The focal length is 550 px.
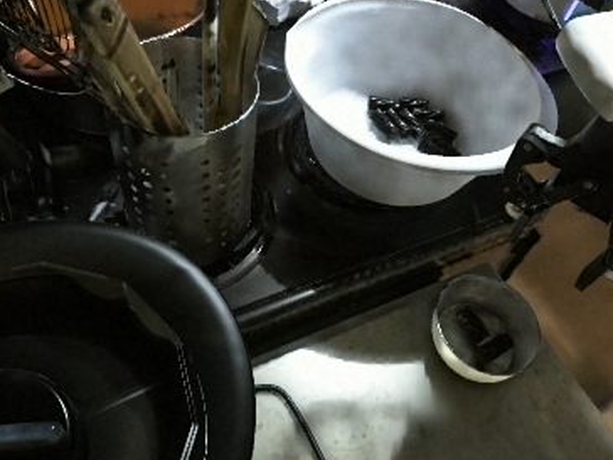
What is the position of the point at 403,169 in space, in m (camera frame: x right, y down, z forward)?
(0.092, -0.059, 0.510)

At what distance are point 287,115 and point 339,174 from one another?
155 millimetres

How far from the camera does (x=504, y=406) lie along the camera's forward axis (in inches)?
22.05

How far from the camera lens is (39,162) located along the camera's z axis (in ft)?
1.946

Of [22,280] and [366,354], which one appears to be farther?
[366,354]

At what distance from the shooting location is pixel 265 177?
63.4 cm

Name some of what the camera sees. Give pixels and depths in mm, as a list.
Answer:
- small steel bowl (504, 317): 612 mm
- large white bowl (334, 54): 642 mm

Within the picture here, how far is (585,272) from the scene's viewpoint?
431 mm

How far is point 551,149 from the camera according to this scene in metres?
0.380

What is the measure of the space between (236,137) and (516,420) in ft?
1.286

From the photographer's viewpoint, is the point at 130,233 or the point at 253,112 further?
the point at 253,112

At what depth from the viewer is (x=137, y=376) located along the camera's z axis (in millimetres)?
221

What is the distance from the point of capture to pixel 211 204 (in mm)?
467

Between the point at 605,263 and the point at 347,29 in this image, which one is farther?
the point at 347,29

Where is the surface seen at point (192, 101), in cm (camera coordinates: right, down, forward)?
(-10.7, -12.3, 51.7)

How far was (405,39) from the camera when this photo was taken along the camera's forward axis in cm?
65.8

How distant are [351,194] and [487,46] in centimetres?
23.9

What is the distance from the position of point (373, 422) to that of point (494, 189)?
0.315 m
